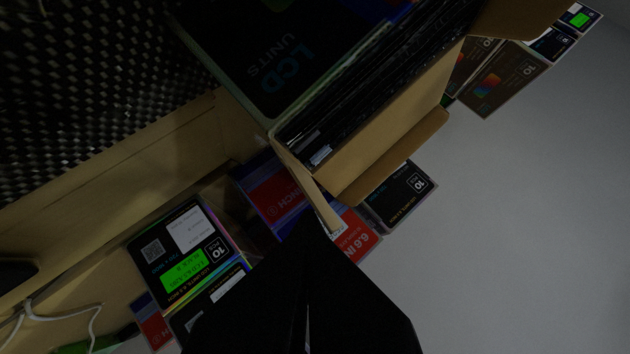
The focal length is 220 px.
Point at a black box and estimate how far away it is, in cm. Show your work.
Pixel: (511, 58)
Opposite edges: (499, 47), (529, 85)
Span in pixels = √((529 − 499)² + (85 − 47)²) = 48 px
Physical span ≈ 9.8 cm
Distance from the camera = focal length × physical span / span in pixels = 220 × 9.8 / 48 = 44.9 cm
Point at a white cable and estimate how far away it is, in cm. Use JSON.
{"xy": [27, 307], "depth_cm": 21.6}
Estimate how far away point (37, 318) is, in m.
0.235
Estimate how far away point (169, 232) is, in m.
0.256
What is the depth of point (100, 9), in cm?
10.3
